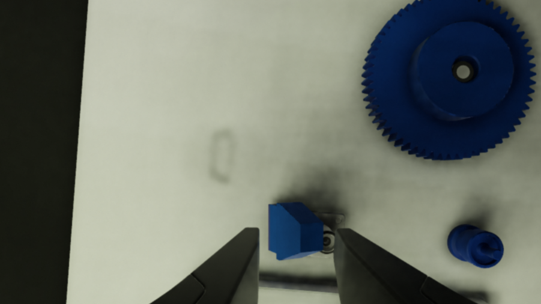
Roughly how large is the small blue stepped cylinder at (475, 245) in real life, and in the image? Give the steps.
Physical size ≈ 2.2 cm
Opposite edges: (448, 235), (502, 256)
Size in pixels = √((502 - 448)² + (256 - 235)²) = 58 px
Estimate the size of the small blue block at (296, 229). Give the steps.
Physical size ≈ 2.0 cm
Opposite edges: (296, 202), (296, 258)
Size in pixels = 258 - 202 = 56 px
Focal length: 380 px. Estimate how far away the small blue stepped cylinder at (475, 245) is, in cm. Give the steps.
Depth = focal length × physical size / size in pixels = 380 × 2.2 / 58 = 14.4 cm
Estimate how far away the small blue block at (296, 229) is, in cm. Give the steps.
Depth = focal length × physical size / size in pixels = 380 × 2.0 / 56 = 13.6 cm
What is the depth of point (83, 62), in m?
0.159
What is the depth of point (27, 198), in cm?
16.0
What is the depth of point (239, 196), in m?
0.153
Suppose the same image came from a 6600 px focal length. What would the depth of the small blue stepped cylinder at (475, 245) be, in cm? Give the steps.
Depth = focal length × physical size / size in pixels = 6600 × 2.2 / 58 = 250.3 cm
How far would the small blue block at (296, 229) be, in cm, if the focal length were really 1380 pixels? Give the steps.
Depth = focal length × physical size / size in pixels = 1380 × 2.0 / 56 = 49.3 cm
